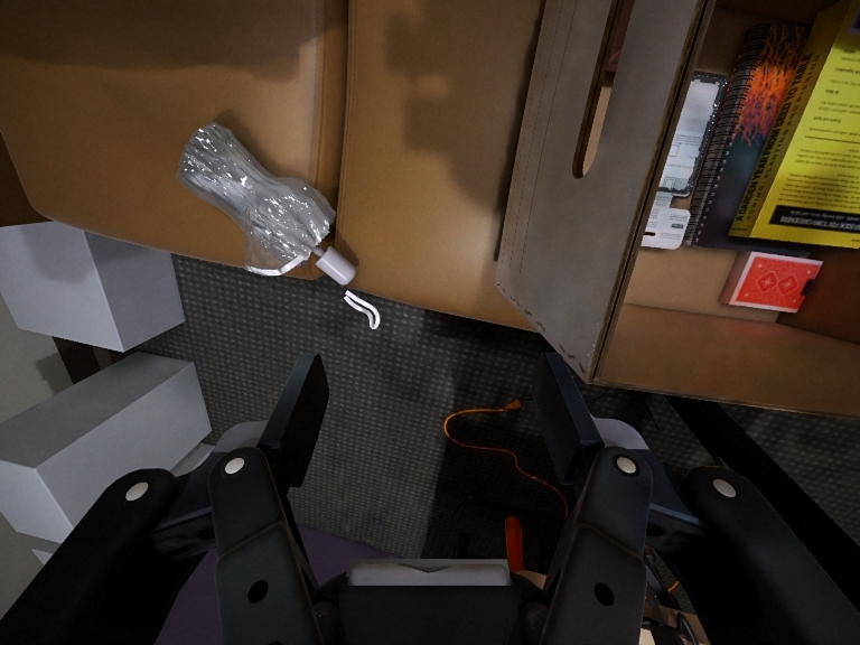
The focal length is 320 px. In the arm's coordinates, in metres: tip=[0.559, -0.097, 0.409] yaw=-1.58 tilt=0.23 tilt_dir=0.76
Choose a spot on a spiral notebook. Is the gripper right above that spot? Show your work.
Spiral notebook: at (711, 225)
Spot straight below the gripper: (469, 224)
Offset right in the image ≈ 0.285 m
Offset up in the image ≈ 0.009 m
Image right, in the arm's axes = (cos(yaw), sin(yaw)) = (cos(-1.58), sin(-1.58)) = (-0.009, -1.000)
Image up, in the arm's axes = (-sin(yaw), cos(yaw)) = (1.000, -0.009)
Move = offset right * image right + offset up * image up = 0.285 * (-0.009, -1.000) + 0.009 * (1.000, -0.009) = (0.006, -0.285) m
New position = tip + move = (0.559, -0.097) + (0.006, -0.285) = (0.565, -0.382) m
Distance to move = sqrt(0.006^2 + (-0.285)^2) = 0.285 m
Lined up (within 0.02 m)? 0.285 >= 0.02, so no
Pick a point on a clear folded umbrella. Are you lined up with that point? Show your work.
Clear folded umbrella: at (265, 223)
Spot straight below the gripper: (469, 224)
Offset right in the image ≈ -0.264 m
Offset up in the image ≈ 0.003 m
Image right, in the arm's axes = (cos(yaw), sin(yaw)) = (cos(-1.58), sin(-1.58)) = (-0.009, -1.000)
Image up, in the arm's axes = (-sin(yaw), cos(yaw)) = (1.000, -0.009)
Move = offset right * image right + offset up * image up = -0.264 * (-0.009, -1.000) + 0.003 * (1.000, -0.009) = (0.005, 0.264) m
New position = tip + move = (0.559, -0.097) + (0.005, 0.264) = (0.564, 0.167) m
Distance to move = sqrt(0.005^2 + 0.264^2) = 0.264 m
Lined up (within 0.02 m)? 0.264 >= 0.02, so no
